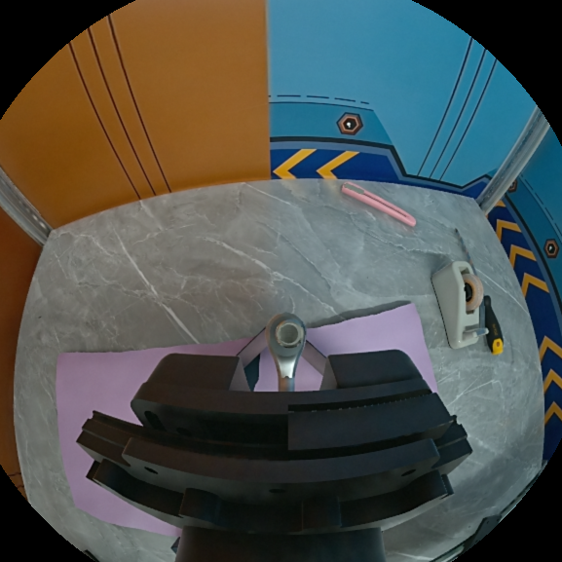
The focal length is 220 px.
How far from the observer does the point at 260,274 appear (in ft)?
0.937

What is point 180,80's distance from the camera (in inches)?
7.98

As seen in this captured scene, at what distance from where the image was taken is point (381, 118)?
28.5 centimetres

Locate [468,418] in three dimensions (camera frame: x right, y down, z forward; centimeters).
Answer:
(26.8, 18.8, 19.1)

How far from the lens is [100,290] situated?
26.9cm

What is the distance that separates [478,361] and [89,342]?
0.585 m

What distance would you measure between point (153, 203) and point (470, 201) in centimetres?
73.0

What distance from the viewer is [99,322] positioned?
0.246 m

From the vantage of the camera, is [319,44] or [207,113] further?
[207,113]

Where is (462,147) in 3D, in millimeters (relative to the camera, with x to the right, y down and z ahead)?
(390, -292, 306)

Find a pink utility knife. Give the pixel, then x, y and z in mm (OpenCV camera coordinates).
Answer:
(393, 209), at (191, -123, 335)

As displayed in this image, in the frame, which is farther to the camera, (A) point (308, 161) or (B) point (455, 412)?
(A) point (308, 161)

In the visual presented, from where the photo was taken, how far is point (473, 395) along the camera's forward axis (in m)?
0.206

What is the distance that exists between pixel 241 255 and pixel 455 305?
0.304 meters

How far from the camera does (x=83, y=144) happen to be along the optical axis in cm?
23.1

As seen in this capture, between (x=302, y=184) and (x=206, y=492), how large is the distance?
40.7cm

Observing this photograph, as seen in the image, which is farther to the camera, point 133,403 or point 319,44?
point 319,44

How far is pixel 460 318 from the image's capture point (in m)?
0.227

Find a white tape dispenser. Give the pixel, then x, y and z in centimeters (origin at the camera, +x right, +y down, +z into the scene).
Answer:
[449,286], at (23.5, 0.5, 24.9)
